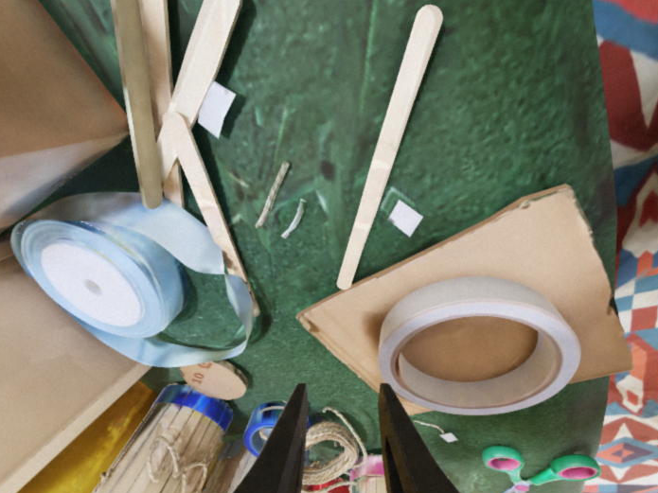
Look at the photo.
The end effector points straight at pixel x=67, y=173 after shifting 13.7 centimetres to the left and 6.8 centimetres up.
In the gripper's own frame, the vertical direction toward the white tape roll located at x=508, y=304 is up.
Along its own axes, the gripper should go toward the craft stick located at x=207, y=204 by 6.7 centimetres to the left and 5.4 centimetres up.
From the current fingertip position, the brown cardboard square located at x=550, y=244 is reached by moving 9.1 centimetres to the right, 4.3 centimetres up and 4.1 centimetres forward.
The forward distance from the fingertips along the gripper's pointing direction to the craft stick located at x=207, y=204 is 6.3 centimetres.
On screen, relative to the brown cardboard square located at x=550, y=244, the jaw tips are lower.
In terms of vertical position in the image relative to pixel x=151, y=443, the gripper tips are further up.
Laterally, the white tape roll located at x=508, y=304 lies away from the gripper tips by 7.3 centimetres to the right.
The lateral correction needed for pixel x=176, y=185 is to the left.
